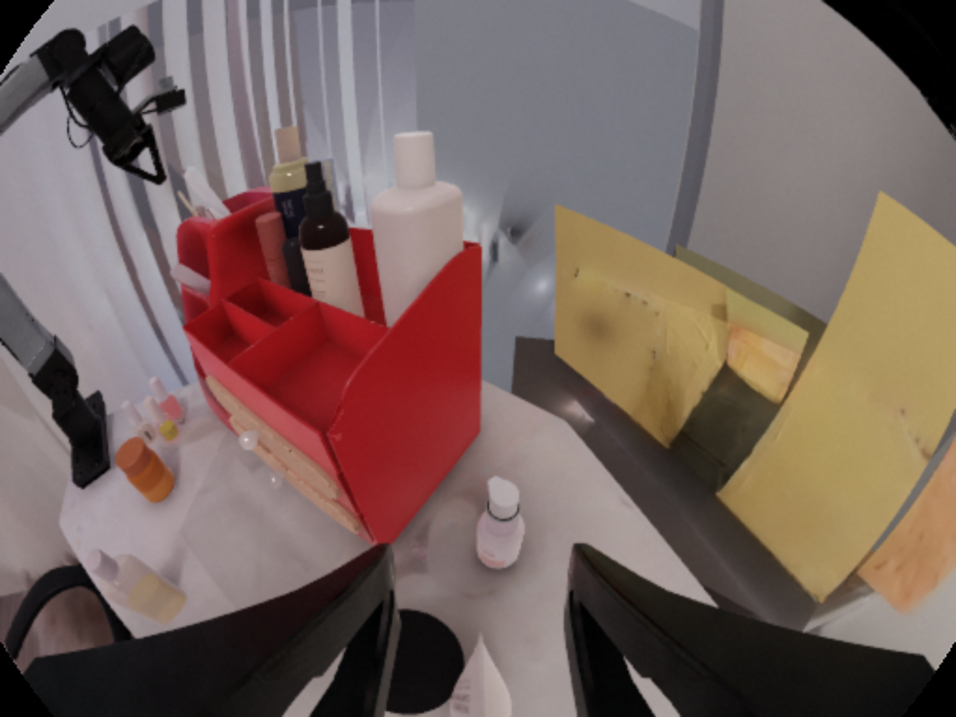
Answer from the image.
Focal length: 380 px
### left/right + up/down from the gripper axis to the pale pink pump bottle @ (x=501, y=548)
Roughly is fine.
2 centimeters right and 12 centimeters down

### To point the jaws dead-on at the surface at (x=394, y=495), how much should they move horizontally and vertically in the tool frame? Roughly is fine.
7 centimeters left and 10 centimeters down

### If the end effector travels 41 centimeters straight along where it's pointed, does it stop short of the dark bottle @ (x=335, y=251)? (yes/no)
No

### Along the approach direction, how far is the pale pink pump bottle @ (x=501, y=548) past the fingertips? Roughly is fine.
Roughly 16 centimeters

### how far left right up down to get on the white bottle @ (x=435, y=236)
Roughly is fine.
3 centimeters left and 10 centimeters up

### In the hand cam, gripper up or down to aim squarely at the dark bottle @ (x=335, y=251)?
Up

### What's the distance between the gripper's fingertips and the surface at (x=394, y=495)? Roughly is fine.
Roughly 23 centimeters

